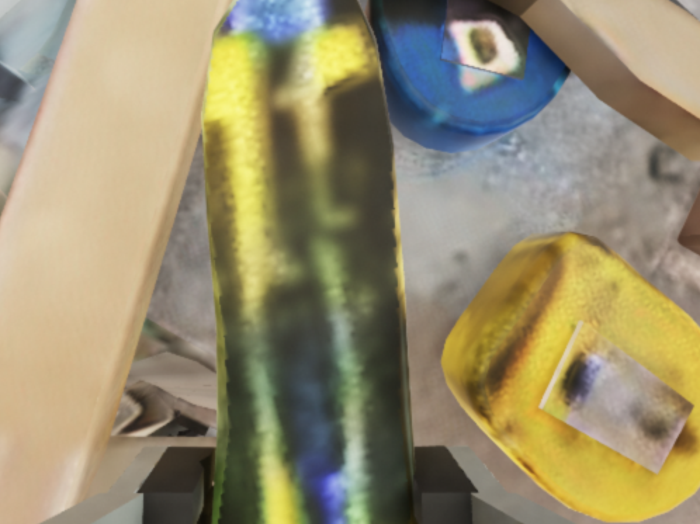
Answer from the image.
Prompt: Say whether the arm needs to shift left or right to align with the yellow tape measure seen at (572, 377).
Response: Right.

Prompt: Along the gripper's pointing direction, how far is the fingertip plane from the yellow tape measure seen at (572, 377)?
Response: 0.9 in.

